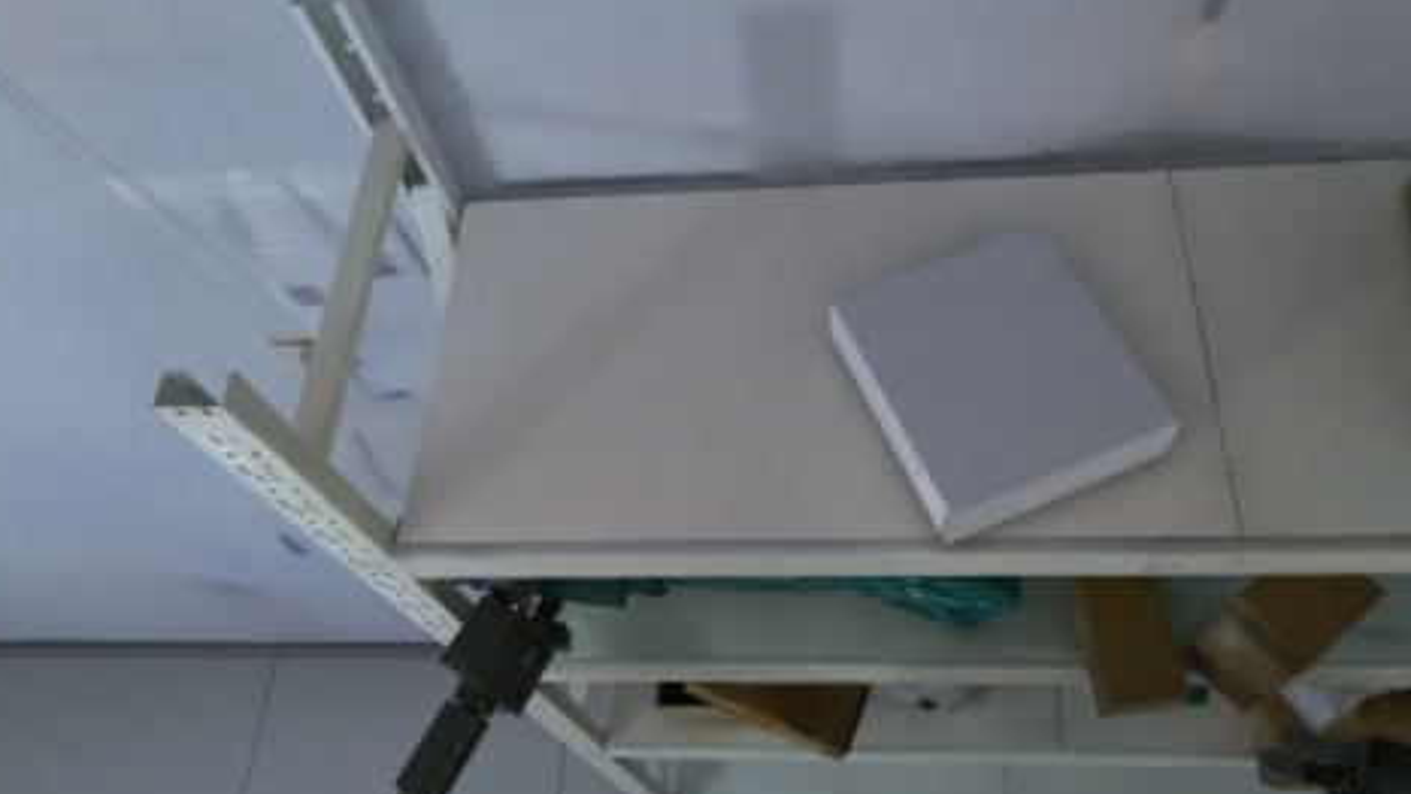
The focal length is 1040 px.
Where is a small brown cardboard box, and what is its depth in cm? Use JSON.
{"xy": [1143, 677], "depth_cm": 107.2}
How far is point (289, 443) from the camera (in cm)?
74.1
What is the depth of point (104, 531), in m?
2.033
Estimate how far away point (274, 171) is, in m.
1.092
